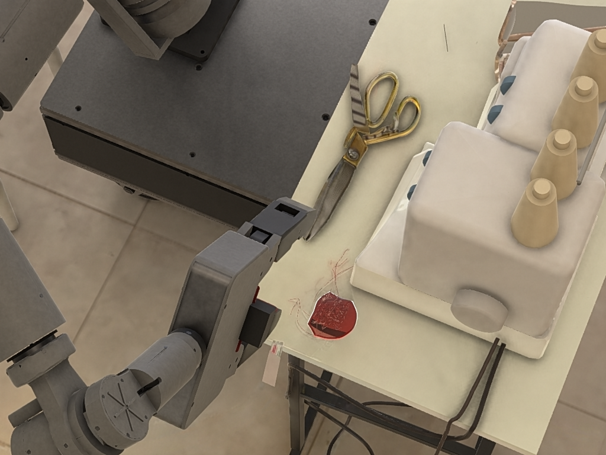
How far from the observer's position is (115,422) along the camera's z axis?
1.239 m

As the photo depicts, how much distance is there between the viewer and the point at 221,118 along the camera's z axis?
2.296m

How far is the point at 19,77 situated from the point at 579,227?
1.964ft

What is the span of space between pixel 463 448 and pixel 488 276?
2.009ft

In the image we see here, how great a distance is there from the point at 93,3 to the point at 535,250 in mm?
515

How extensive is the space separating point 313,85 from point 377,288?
24.61 inches

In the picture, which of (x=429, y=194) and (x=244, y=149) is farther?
(x=244, y=149)

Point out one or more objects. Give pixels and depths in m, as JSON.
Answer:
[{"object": "dark red scrap", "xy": [329, 317], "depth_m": 1.781}, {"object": "gold handled scissors", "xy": [345, 169], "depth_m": 1.856}]

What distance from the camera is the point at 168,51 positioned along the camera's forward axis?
2344 mm

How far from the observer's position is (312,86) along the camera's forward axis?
91.26 inches

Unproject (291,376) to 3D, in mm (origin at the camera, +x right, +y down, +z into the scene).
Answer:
(-16, 208, 2067)

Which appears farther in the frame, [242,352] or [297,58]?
[297,58]

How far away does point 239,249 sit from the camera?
1.441 meters

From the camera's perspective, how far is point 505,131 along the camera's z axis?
1.584m

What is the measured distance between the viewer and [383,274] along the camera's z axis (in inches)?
68.20

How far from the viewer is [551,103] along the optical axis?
1594 mm

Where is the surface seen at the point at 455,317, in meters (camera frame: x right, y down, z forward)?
(0.174, 0.102, 1.676)

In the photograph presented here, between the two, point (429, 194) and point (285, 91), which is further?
point (285, 91)
